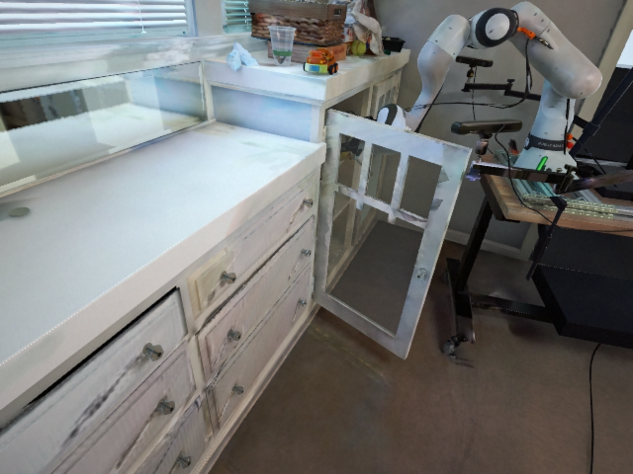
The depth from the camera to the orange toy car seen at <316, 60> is 1.10 m.
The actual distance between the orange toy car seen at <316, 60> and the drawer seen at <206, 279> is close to 0.74 m.
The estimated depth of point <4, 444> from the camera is 0.50 m.
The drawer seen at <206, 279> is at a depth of 0.84 m.
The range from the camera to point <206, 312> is 0.89 m.
